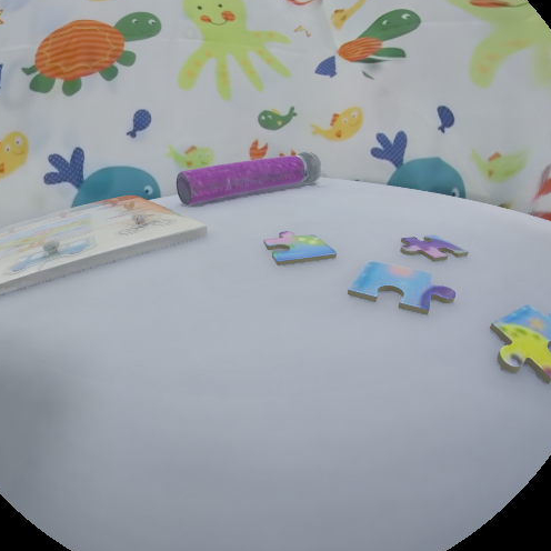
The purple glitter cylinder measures 3.7 cm across.
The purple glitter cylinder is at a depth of 24.6 cm.
